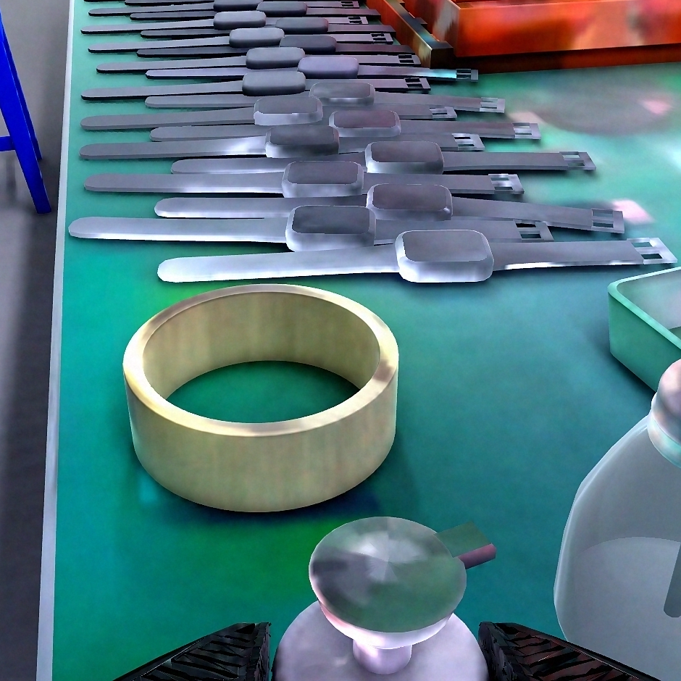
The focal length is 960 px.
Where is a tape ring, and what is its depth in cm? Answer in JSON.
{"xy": [215, 328], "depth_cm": 37.9}
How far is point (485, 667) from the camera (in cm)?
14.9
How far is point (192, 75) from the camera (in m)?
0.706
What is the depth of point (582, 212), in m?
0.498
